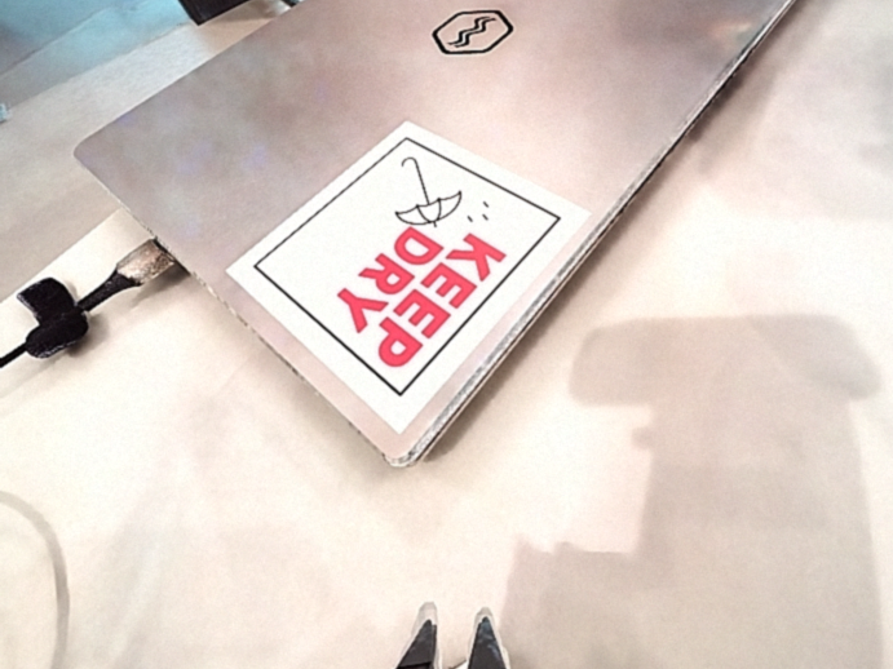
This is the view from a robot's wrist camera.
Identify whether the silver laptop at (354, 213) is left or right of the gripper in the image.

It's left for the silver laptop.

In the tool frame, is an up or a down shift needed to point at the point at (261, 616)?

The gripper should go down.

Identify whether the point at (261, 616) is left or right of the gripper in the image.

It's left for the point at (261, 616).

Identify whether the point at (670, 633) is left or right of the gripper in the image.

It's right for the point at (670, 633).

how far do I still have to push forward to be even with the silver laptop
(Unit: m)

Still 0.095 m.

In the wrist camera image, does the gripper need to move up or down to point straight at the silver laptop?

That's a move up.

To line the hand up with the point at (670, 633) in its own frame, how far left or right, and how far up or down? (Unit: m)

Shift 0.048 m right and 0.020 m down.

